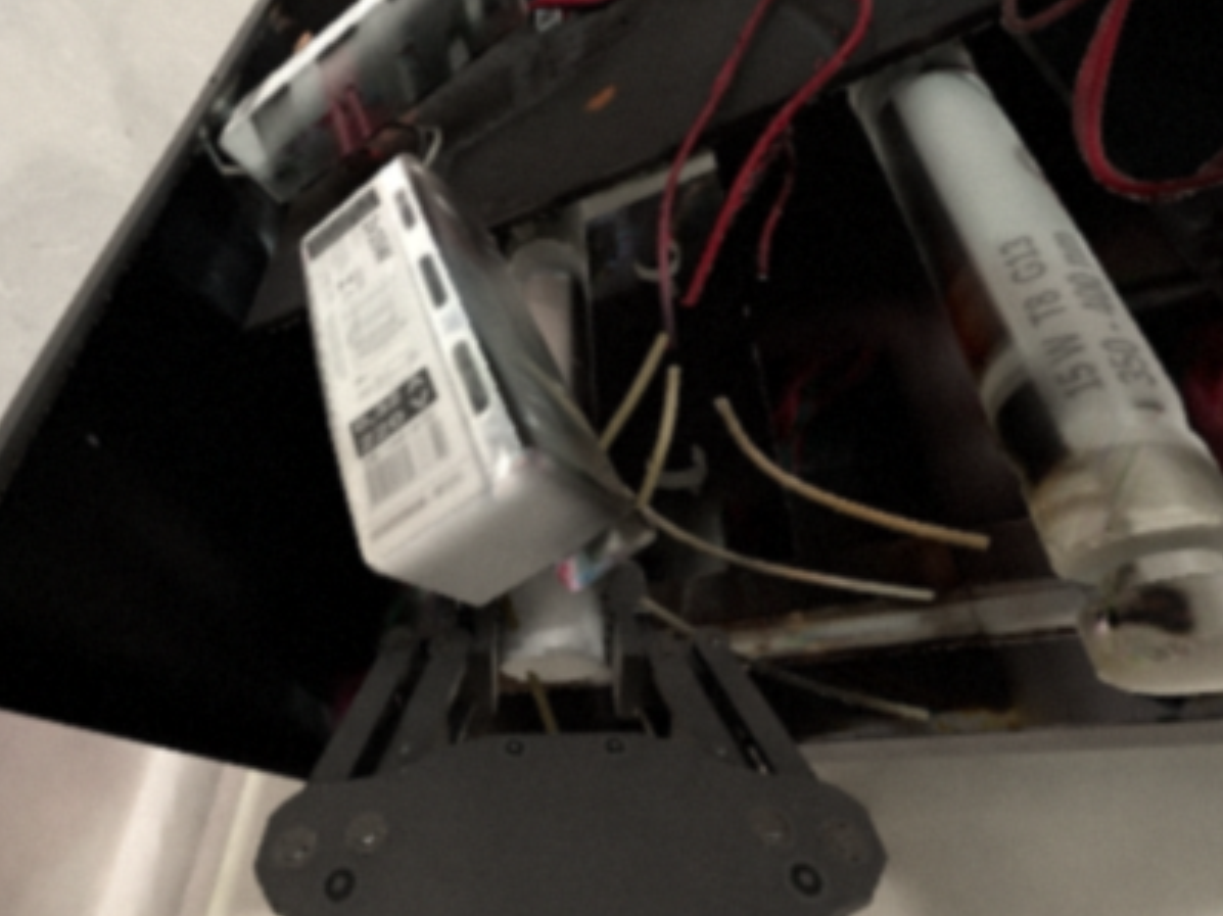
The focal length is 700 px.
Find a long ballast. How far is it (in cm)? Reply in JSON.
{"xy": [409, 402], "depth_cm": 12.6}
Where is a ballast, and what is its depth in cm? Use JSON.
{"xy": [350, 59], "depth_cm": 22.0}
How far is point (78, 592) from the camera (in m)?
0.17
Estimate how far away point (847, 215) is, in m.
0.27
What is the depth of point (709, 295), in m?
0.42
